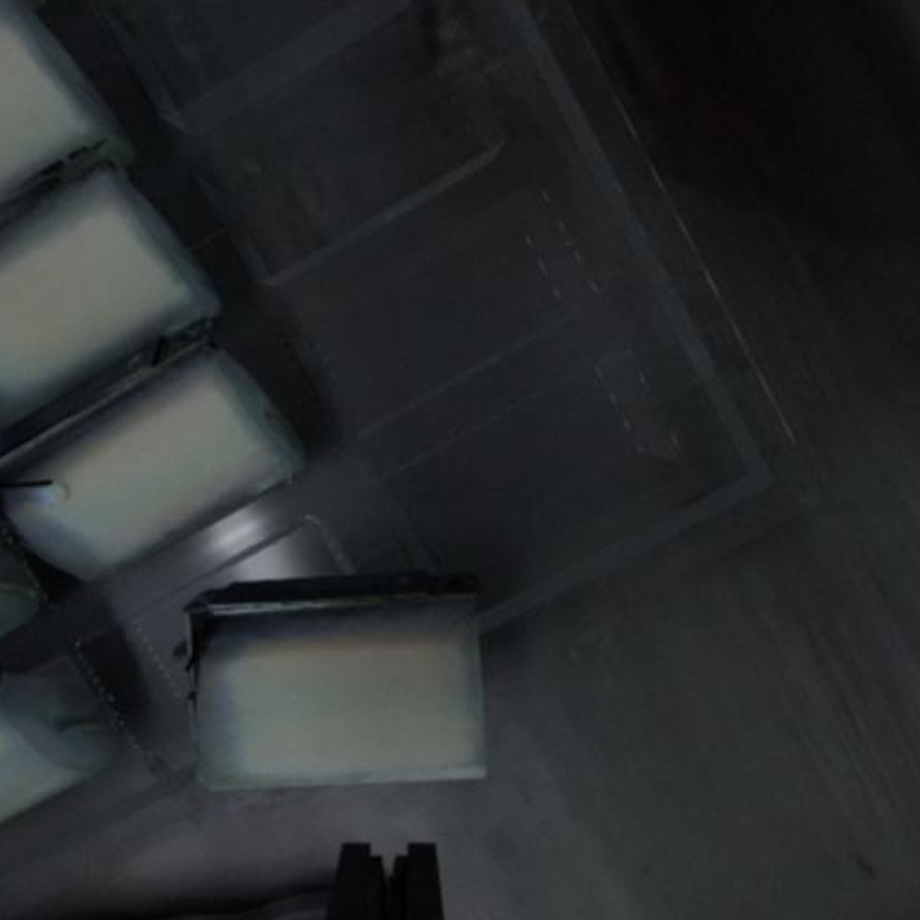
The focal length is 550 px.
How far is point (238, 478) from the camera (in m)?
0.145
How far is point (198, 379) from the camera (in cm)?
13.4
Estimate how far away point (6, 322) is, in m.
0.137
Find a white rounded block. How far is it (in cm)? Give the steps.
Pixel: (335, 701)
Opposite edges: (190, 685), (480, 672)
Apparent size = √((480 − 190)² + (685 − 672)²) = 290 px
Physical size ≈ 6.8 cm
Depth = focal length × physical size / apparent size = 550 × 6.8 / 290 = 12.9 cm
